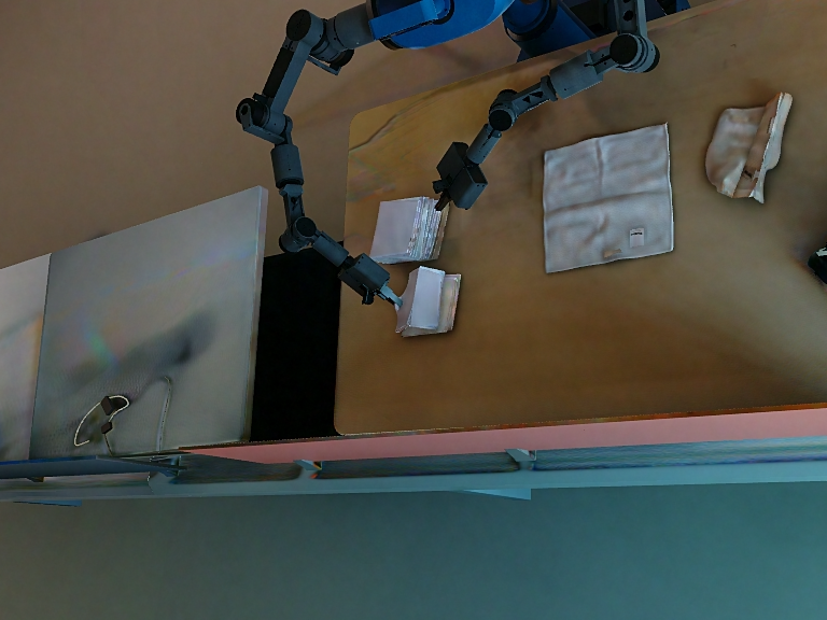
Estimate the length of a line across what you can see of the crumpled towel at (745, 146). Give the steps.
Actual size ≈ 20.8 cm
Opposite edges: (729, 196), (759, 106)
Size in pixels = √((759 - 729)² + (196 - 106)²) = 95 px
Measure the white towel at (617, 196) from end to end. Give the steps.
Actual size ≈ 30.4 cm
Opposite edges: (544, 209), (670, 187)
Size in pixels = √((670 - 544)² + (209 - 187)²) = 128 px
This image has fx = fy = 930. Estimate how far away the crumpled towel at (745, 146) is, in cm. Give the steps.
Depth = focal length × actual size / size in pixels = 930 × 20.8 / 95 = 203.6 cm
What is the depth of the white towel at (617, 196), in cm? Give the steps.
Depth = focal length × actual size / size in pixels = 930 × 30.4 / 128 = 220.9 cm
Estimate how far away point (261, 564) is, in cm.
343.0
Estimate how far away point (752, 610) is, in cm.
244.4
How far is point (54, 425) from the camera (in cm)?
308.6
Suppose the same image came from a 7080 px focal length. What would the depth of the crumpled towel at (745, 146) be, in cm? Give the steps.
Depth = focal length × actual size / size in pixels = 7080 × 20.8 / 95 = 1550.1 cm
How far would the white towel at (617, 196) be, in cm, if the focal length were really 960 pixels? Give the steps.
Depth = focal length × actual size / size in pixels = 960 × 30.4 / 128 = 228.0 cm
